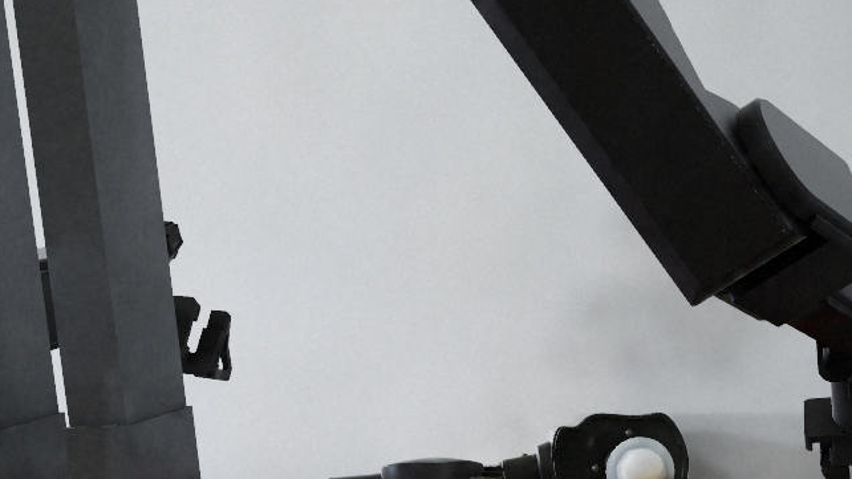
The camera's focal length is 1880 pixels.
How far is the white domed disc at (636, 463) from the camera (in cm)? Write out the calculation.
Actual span ≈ 6.0 cm
Edge pixels: (606, 472), (669, 455)
Span in pixels = √((669 - 606)² + (472 - 455)²) = 65 px
Distance from the camera = focal length × actual span / span in pixels = 1880 × 6.0 / 65 = 173.5 cm
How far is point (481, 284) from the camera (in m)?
1.99
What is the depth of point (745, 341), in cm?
182.7
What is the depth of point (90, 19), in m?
1.08
